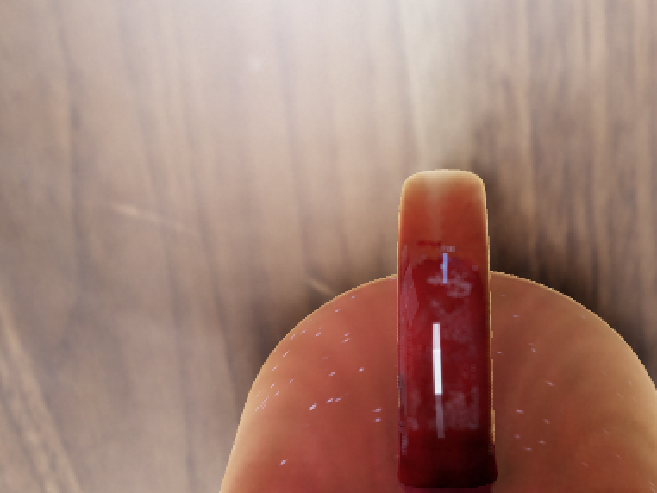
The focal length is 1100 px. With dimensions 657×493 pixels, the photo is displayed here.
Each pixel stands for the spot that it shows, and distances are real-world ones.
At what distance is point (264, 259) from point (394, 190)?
28mm

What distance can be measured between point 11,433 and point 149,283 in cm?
4.7

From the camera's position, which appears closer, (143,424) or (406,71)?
(406,71)

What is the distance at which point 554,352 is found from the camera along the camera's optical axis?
0.173m

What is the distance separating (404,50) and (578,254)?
4.9 centimetres

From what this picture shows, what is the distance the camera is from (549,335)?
0.584ft

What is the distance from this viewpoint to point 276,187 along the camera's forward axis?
7.77 inches

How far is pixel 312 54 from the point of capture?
0.611 ft

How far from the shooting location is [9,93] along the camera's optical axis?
195 millimetres

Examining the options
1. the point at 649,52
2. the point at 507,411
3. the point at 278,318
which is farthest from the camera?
the point at 278,318

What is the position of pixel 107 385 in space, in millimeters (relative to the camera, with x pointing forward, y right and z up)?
(219, -43, -27)

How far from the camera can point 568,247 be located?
0.197m

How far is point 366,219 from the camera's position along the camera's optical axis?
199mm

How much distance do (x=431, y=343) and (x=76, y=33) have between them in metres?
0.091

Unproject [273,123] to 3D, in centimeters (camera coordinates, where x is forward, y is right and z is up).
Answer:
(19.2, -1.0, 2.1)

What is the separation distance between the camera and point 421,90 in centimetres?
18.7

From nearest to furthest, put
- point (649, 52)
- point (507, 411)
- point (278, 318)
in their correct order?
1. point (507, 411)
2. point (649, 52)
3. point (278, 318)

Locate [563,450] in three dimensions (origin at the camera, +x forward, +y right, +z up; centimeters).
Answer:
(14.9, 3.2, -2.8)

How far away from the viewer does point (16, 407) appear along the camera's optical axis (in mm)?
224

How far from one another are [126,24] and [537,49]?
0.069 m

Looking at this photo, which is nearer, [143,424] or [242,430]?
[242,430]

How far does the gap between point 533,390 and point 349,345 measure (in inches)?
1.29

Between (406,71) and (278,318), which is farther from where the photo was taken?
(278,318)
